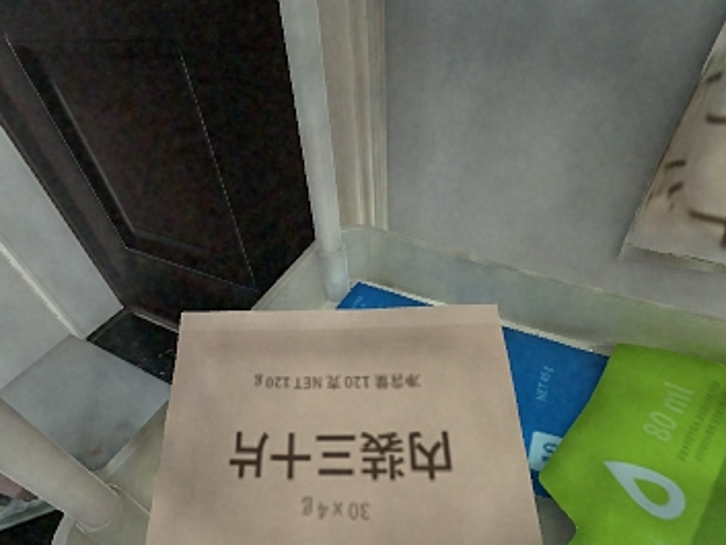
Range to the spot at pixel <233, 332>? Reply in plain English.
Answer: It's 10.7 cm away.
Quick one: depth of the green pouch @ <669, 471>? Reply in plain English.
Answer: I'd estimate 16.5 cm.
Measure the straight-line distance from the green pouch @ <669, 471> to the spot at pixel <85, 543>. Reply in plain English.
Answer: Around 23.0 cm.
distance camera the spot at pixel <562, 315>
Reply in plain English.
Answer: The camera is 23.4 cm from the spot at pixel <562, 315>.
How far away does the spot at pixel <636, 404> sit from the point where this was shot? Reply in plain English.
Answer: 19.1 cm.
